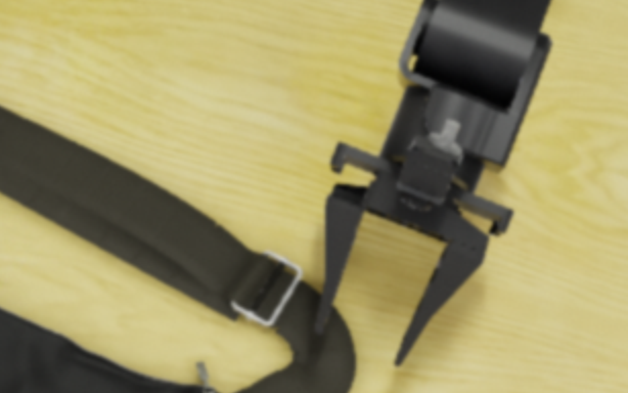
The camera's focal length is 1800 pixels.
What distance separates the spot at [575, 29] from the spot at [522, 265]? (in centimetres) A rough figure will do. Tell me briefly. Somewhere around 18 cm.
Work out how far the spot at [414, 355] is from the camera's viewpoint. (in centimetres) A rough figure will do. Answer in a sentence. Its depth is about 107 cm.
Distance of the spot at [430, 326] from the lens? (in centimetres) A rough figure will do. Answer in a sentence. The spot at [430, 326] sits about 108 cm away.
